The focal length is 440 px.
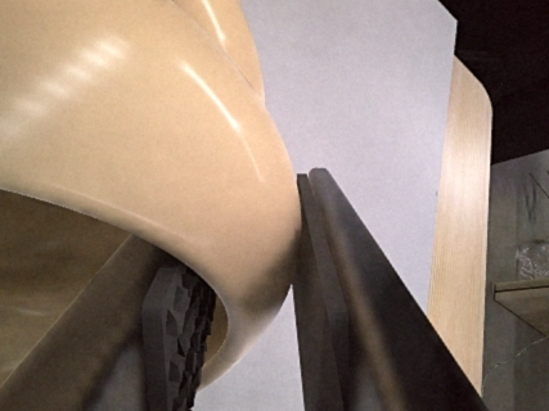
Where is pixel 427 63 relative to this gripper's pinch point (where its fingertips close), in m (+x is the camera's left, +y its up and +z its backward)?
(-0.131, 0.123, -0.280)

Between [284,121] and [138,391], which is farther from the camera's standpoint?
[284,121]

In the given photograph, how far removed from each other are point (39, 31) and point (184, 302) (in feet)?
0.098

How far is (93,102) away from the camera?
0.117 ft

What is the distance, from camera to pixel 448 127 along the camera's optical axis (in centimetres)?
41.2

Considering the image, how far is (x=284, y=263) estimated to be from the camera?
62mm

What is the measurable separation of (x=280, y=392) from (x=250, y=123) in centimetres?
18.6

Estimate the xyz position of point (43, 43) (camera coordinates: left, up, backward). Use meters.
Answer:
(0.018, 0.012, -0.033)

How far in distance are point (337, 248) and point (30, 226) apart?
0.106 m

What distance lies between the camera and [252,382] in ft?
0.656

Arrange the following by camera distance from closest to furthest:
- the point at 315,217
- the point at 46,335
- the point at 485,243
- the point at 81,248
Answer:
the point at 46,335, the point at 315,217, the point at 81,248, the point at 485,243

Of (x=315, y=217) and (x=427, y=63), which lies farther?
(x=427, y=63)

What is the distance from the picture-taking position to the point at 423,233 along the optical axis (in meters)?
0.309

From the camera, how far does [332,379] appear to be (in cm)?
4.3

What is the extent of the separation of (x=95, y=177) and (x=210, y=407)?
17.2cm

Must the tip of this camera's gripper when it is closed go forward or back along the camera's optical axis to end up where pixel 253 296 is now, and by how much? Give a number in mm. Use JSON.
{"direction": "back", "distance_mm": 34}

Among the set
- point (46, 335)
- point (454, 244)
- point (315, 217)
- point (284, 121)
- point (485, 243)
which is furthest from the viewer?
point (485, 243)

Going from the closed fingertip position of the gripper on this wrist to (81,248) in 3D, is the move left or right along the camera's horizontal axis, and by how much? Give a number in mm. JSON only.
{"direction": "left", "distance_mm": 53}

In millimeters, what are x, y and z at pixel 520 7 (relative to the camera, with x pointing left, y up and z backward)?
(-730, 591, -1339)

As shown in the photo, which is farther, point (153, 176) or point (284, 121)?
point (284, 121)

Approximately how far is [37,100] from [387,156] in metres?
0.290

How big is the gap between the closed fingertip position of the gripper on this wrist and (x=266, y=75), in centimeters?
18.1

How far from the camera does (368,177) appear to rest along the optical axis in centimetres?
28.7

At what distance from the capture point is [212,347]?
96 mm

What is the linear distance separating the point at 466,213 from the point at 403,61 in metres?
0.145

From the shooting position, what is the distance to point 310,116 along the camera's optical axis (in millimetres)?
269

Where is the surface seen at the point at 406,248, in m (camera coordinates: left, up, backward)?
(-0.087, -0.028, -0.293)
